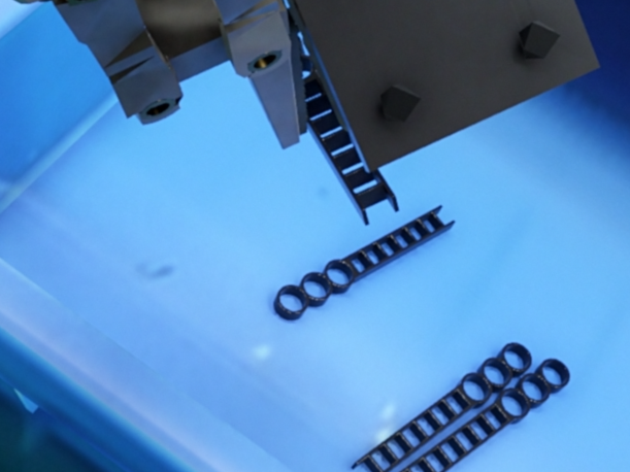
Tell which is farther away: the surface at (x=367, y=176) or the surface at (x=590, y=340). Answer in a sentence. Of the two, the surface at (x=367, y=176) and the surface at (x=590, y=340), the farther is the surface at (x=590, y=340).
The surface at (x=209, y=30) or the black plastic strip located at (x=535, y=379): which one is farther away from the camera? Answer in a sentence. Comparing the black plastic strip located at (x=535, y=379) and the surface at (x=209, y=30), the more distant object is the black plastic strip located at (x=535, y=379).
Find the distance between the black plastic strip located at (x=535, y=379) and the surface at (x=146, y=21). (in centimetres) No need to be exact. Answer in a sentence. The vector from the black plastic strip located at (x=535, y=379) to the surface at (x=146, y=21) has a length of 21 cm.
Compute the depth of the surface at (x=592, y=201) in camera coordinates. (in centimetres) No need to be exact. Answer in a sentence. Seen from the camera, the surface at (x=592, y=201) lies at a depth of 40 cm.
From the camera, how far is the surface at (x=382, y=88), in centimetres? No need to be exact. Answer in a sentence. The camera sees the surface at (x=382, y=88) at a depth of 12 cm.
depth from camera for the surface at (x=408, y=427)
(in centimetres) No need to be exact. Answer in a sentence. By my estimate, the surface at (x=408, y=427) is 33 cm from the camera.
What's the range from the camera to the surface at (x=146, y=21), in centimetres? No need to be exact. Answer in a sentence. The surface at (x=146, y=21) lies at roughly 18 cm from the camera.
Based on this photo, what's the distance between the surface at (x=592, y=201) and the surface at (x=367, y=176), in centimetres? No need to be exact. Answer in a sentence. The real-world distance between the surface at (x=592, y=201) and the surface at (x=367, y=176) is approximately 19 cm.
